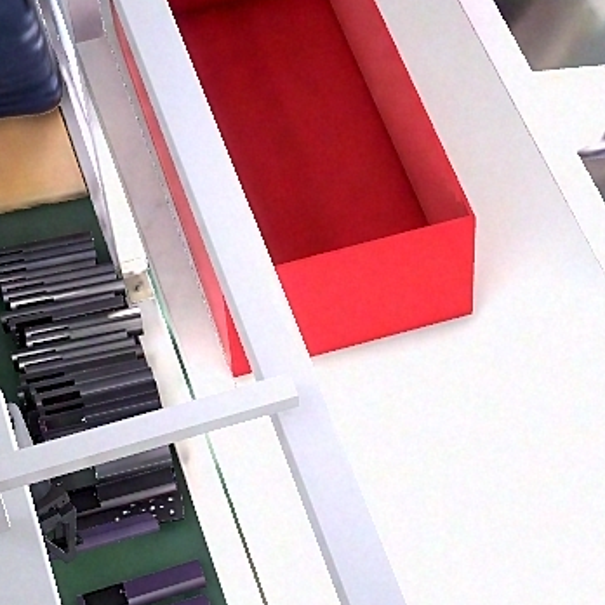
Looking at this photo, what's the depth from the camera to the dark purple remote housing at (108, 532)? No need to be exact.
Around 2.5 metres.
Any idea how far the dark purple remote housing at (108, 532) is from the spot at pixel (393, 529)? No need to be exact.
Roughly 0.6 metres in a straight line.
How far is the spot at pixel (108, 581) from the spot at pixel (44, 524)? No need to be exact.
That's roughly 0.2 metres.
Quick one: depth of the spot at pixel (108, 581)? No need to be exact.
Somewhere near 2.6 metres.
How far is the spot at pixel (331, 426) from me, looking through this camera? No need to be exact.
About 1.5 metres from the camera.
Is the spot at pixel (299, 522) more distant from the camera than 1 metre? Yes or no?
yes
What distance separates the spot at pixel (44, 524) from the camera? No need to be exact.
It's roughly 2.4 metres from the lens.
